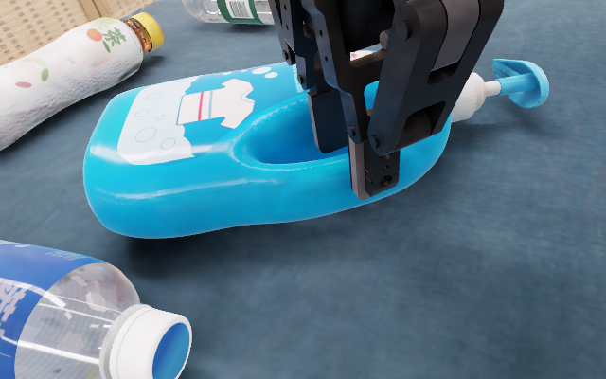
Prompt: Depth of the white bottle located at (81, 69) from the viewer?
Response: Approximately 37.1 centimeters

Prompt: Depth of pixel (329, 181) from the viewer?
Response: Approximately 19.5 centimeters

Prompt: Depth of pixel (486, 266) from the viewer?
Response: Approximately 19.5 centimeters

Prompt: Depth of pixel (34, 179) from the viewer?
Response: Approximately 31.1 centimeters

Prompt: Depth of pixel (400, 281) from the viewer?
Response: Approximately 19.6 centimeters

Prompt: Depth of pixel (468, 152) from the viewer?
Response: Approximately 26.1 centimeters

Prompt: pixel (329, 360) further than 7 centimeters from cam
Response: Yep

